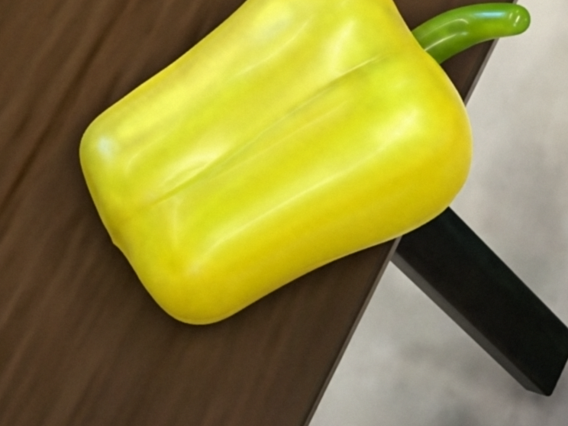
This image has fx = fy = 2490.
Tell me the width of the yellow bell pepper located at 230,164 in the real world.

Probably around 44 millimetres.

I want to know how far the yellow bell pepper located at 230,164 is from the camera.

Close to 381 millimetres.

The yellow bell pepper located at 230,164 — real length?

around 69 millimetres

